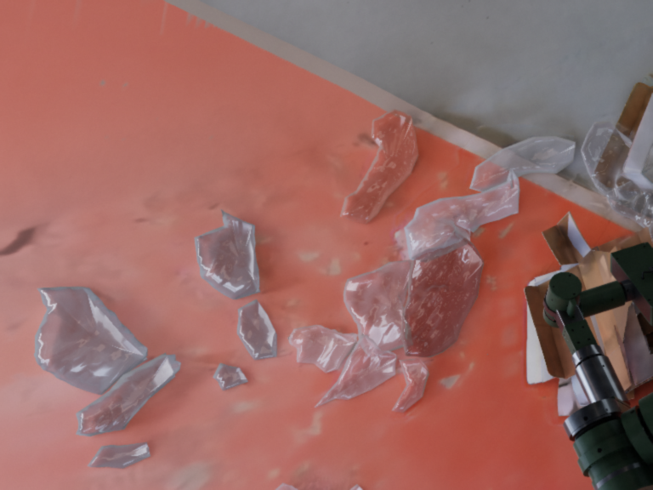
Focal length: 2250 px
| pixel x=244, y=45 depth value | 4.95 meters. |
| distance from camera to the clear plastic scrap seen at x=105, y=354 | 4.63 meters. |
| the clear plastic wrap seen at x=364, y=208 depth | 4.46 meters. |
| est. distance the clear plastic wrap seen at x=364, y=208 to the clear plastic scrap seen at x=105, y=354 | 0.63 meters. |
